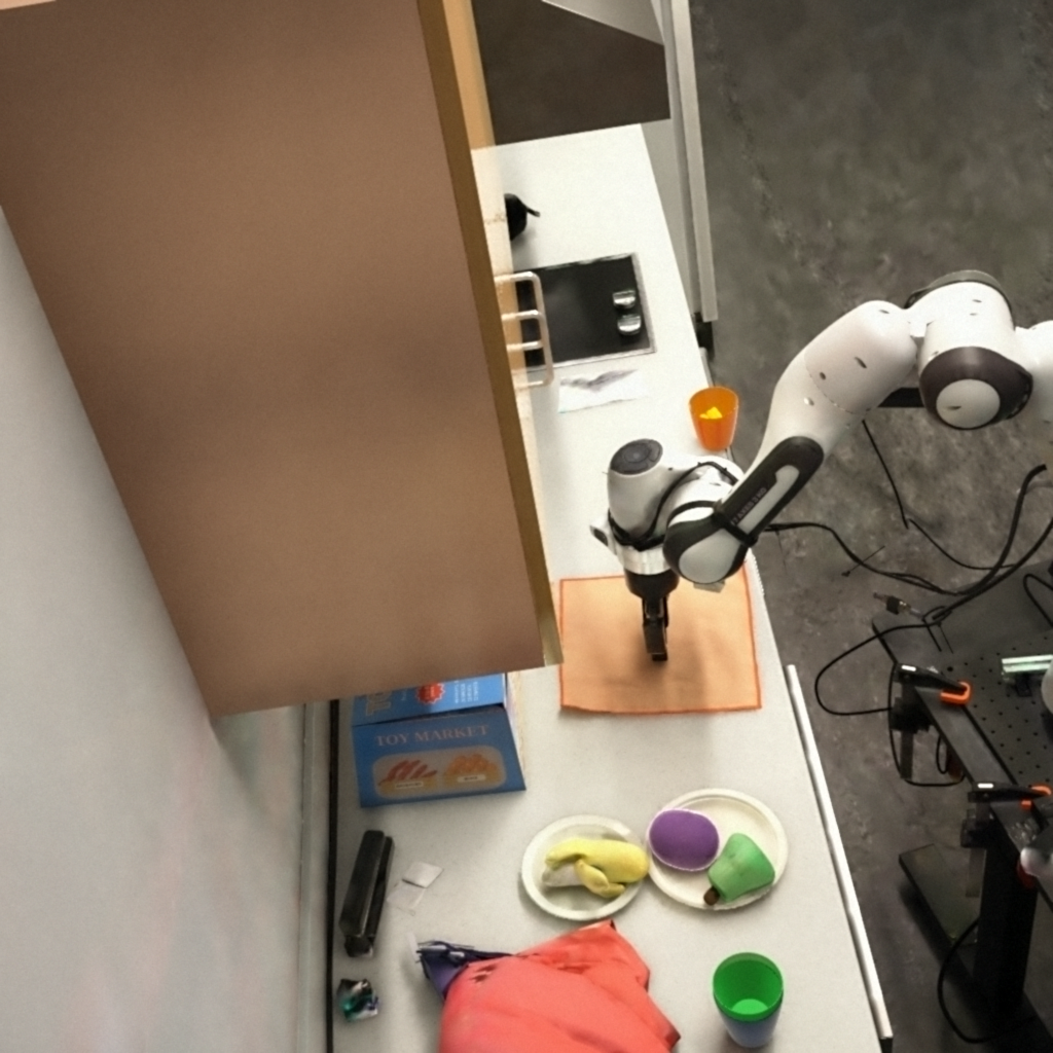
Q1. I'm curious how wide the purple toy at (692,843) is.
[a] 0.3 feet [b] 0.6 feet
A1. [a] 0.3 feet

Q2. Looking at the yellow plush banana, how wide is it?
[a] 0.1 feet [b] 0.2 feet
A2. [b] 0.2 feet

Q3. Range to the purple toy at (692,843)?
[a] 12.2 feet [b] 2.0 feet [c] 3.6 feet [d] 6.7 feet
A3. [d] 6.7 feet

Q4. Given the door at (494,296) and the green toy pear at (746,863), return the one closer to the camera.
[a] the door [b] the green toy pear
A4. [a] the door

